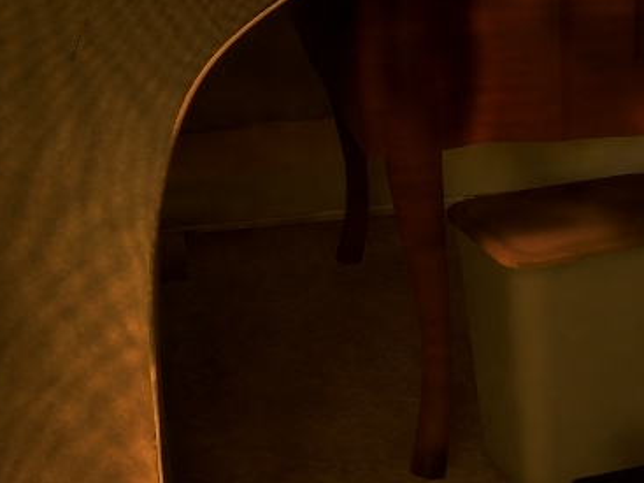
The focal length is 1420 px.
Taking depth into account, what's the distance between pixel <330, 264> and the bin at <606, 346>?

Approx. 0.67 m

Estimate the true distance between pixel <395, 281> and pixel <455, 183>.

Approx. 0.28 m

Which is the closer of the two, the bin at <606, 346> or pixel <455, 183>?

The bin at <606, 346>

